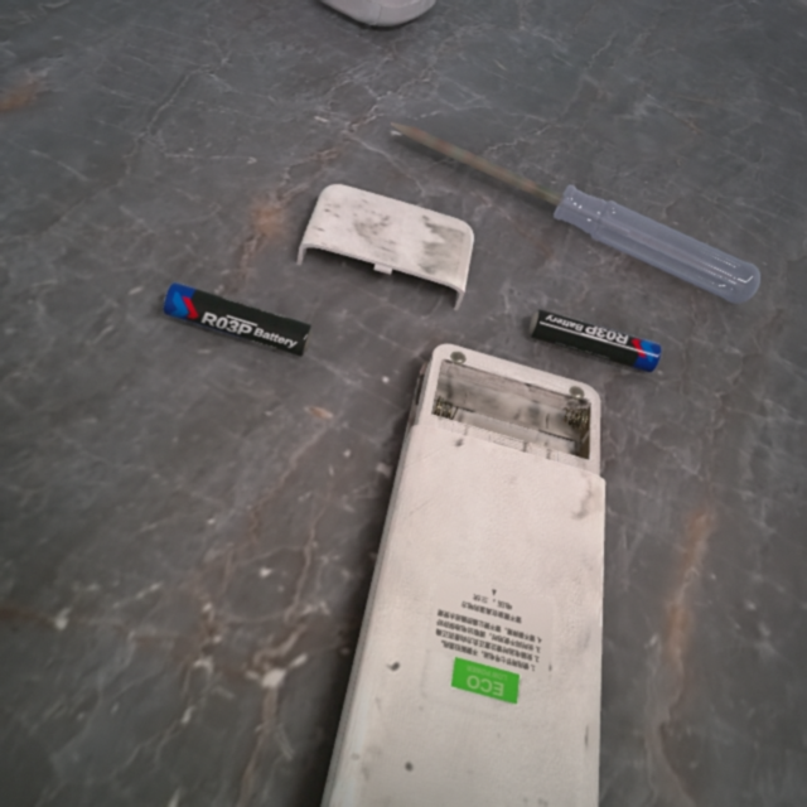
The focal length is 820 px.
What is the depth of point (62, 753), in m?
0.166
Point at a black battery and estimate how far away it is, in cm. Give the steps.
Location: (226, 317)
Edges: (165, 296), (310, 341)
Size in pixels = sqrt((310 - 165)^2 + (341 - 296)^2) = 152 px
Actual size: about 4.3 cm
Distance from the camera = focal length * actual size / size in pixels = 820 * 4.3 / 152 = 23.2 cm
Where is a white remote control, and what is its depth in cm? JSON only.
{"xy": [441, 695], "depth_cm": 17.3}
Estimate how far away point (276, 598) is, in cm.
19.6
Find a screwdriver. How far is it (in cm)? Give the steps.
Location: (667, 241)
Edges: (392, 125), (756, 289)
Size in pixels = sqrt((756 - 392)^2 + (289 - 125)^2) = 399 px
Actual size: about 14.8 cm
Distance from the camera = focal length * actual size / size in pixels = 820 * 14.8 / 399 = 30.4 cm
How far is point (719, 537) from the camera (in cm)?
23.8
